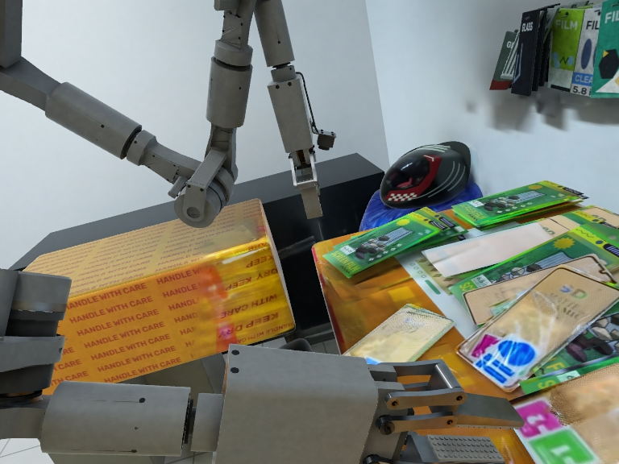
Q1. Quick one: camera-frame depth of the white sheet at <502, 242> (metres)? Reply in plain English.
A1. The camera is separated from the white sheet at <502, 242> by 0.596 m.

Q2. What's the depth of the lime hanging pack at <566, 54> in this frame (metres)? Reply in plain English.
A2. Relative to the camera, the lime hanging pack at <566, 54> sits at a depth of 0.987 m.

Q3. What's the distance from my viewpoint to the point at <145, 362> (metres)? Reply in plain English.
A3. Relative to the camera, the point at <145, 362> sits at a depth of 1.338 m.

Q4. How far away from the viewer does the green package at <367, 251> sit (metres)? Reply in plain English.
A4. The depth at the green package at <367, 251> is 0.657 m.

